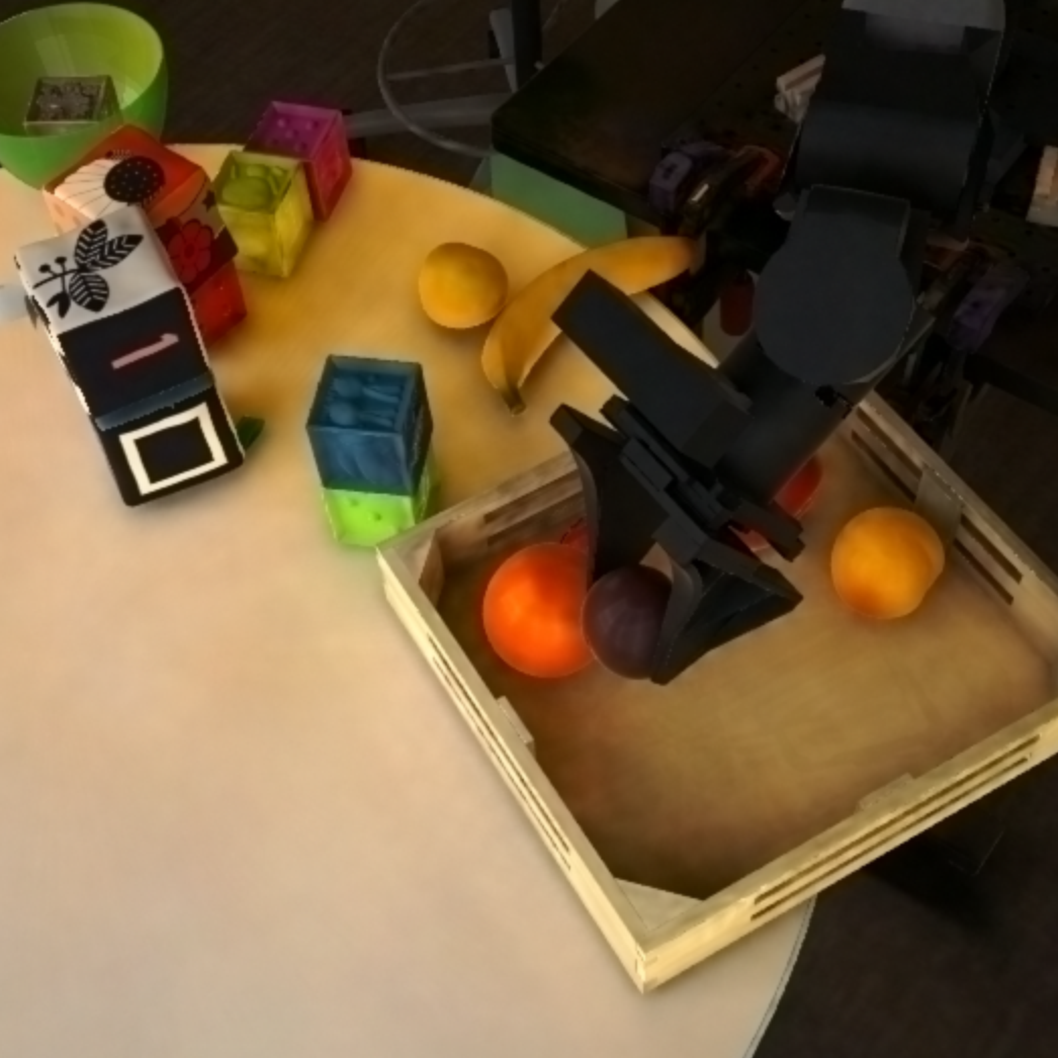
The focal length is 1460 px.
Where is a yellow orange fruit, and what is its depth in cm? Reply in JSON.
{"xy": [887, 543], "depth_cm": 78.9}
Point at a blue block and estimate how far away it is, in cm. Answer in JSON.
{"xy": [361, 423], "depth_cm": 80.4}
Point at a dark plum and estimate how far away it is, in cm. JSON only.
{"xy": [636, 591], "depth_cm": 67.9}
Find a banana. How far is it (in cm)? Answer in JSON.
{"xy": [535, 332], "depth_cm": 93.4}
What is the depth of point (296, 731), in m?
0.827
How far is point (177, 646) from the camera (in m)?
0.864
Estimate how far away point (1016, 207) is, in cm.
103.6
